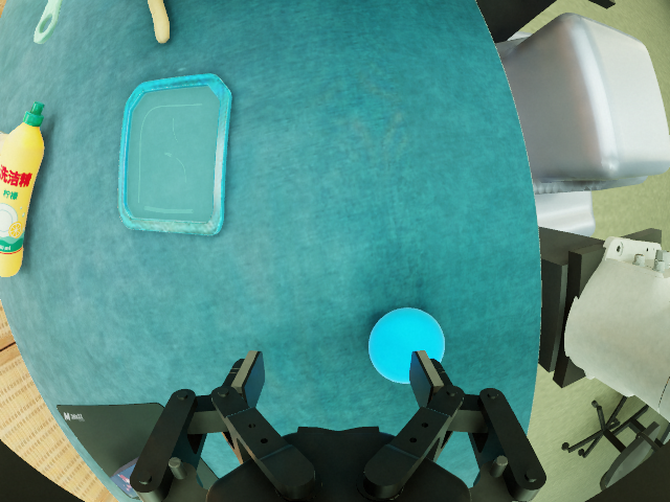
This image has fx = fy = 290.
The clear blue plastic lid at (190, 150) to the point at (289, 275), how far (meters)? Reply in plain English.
The distance from the clear blue plastic lid at (190, 150) to the point at (289, 275) is 0.139 meters.
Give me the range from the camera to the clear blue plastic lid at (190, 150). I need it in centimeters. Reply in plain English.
In camera coordinates, the clear blue plastic lid at (190, 150) has a depth of 21.8 centimeters.
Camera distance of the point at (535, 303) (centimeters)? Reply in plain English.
The range from the camera to the point at (535, 303) is 25.1 centimeters.
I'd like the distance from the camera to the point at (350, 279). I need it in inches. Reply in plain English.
From where the picture was taken, the point at (350, 279) is about 9.6 inches away.
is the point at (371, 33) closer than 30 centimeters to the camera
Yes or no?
Yes
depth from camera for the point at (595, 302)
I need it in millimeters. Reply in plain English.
From the lens, the point at (595, 302) is about 210 millimeters away.
